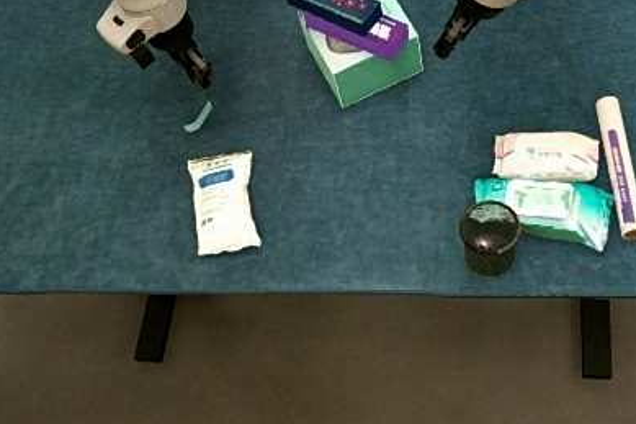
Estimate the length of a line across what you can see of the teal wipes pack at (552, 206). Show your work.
True size ≈ 22.1 cm
Edges: (474, 187), (608, 221)
Apparent size = √((608 − 474)² + (221 − 187)²) = 138 px
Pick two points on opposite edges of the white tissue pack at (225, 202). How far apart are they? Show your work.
True size ≈ 9.4 cm
Edges: (194, 206), (248, 200)
Apparent size = √((248 − 194)² + (206 − 200)²) = 54 px
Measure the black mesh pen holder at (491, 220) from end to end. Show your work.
True size ≈ 12.5 cm
Edges: (490, 200), (490, 278)
Apparent size = 278 − 200 = 78 px
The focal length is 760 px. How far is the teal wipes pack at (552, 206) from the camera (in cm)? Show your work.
Distance from the camera = focal length × true size ÷ apparent size = 760 × 22.1 ÷ 138 = 121.7 cm
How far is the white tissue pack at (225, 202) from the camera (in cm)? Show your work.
Distance from the camera = focal length × true size ÷ apparent size = 760 × 9.4 ÷ 54 = 132.3 cm
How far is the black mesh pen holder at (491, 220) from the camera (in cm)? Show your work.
Distance from the camera = focal length × true size ÷ apparent size = 760 × 12.5 ÷ 78 = 121.8 cm
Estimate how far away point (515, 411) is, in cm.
184.8
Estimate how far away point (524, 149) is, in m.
1.252
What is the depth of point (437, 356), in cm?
193.0
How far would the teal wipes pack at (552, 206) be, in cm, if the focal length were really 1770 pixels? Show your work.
Distance from the camera = focal length × true size ÷ apparent size = 1770 × 22.1 ÷ 138 = 283.5 cm
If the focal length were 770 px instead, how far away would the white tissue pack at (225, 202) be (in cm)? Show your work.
Distance from the camera = focal length × true size ÷ apparent size = 770 × 9.4 ÷ 54 = 134.0 cm
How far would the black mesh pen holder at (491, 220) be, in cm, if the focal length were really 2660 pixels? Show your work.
Distance from the camera = focal length × true size ÷ apparent size = 2660 × 12.5 ÷ 78 = 426.3 cm
